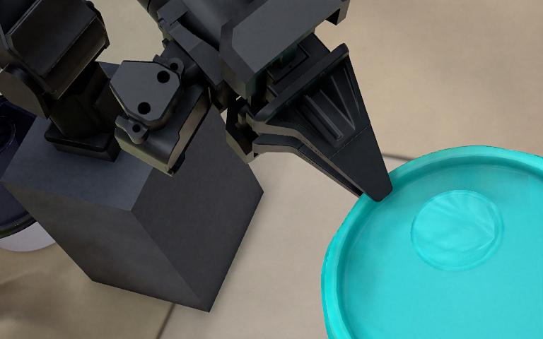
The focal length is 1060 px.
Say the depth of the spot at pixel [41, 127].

0.951 m

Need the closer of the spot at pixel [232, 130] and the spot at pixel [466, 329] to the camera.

the spot at pixel [466, 329]

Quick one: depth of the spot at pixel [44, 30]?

0.783 m

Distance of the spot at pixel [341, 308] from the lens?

0.514 m

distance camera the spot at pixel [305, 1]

0.466 m

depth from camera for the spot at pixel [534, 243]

0.508 m

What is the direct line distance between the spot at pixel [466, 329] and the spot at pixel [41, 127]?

0.556 m

